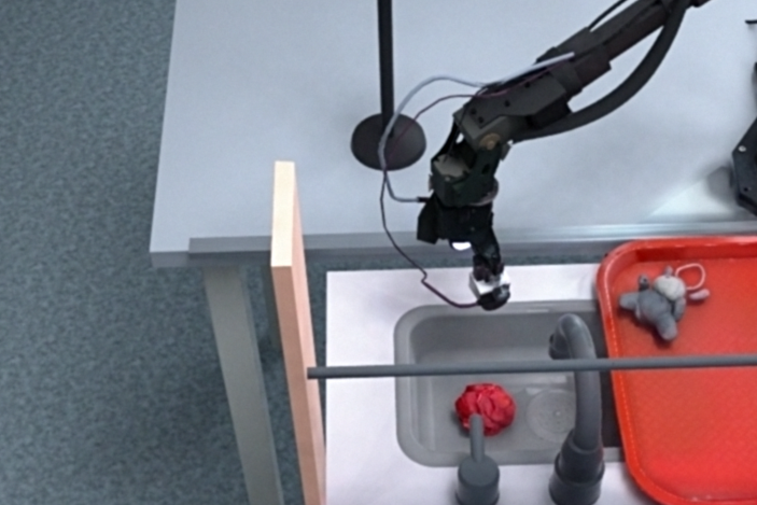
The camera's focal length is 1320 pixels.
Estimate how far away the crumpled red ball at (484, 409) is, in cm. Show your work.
Actual size ~ 5.7 cm
Endpoints: (455, 409), (515, 409)
Apparent size = 515 - 455 = 60 px
Depth = focal length * actual size / apparent size = 1320 * 5.7 / 60 = 125.4 cm
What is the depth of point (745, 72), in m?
1.431
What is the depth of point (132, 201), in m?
2.372
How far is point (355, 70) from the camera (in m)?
1.449
